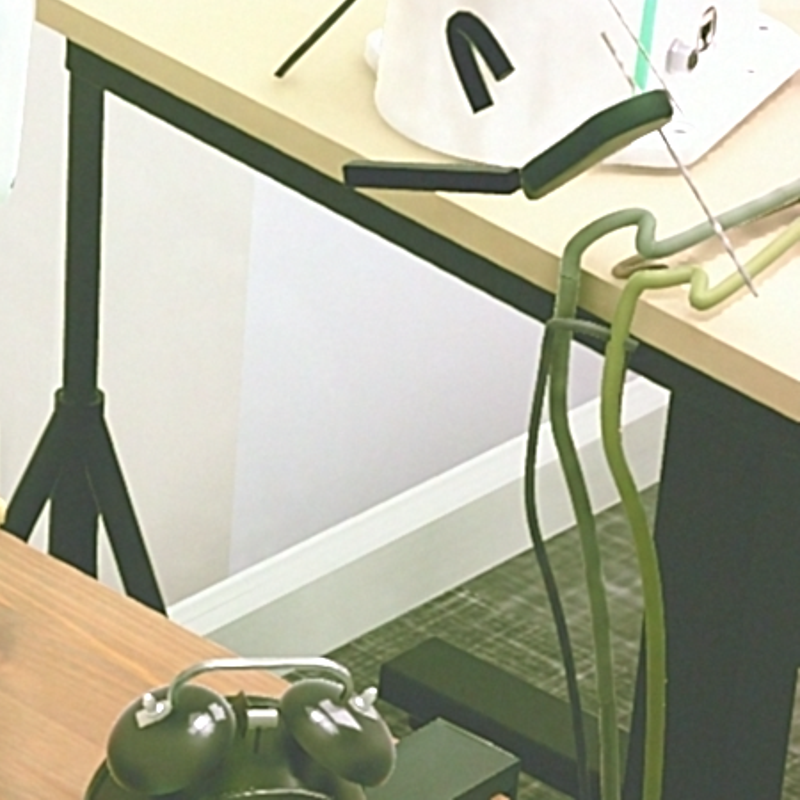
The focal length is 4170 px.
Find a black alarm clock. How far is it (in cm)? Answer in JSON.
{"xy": [160, 733], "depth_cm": 132.4}
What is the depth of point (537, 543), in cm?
187.6
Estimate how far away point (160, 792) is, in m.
1.32
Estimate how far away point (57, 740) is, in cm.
152.5
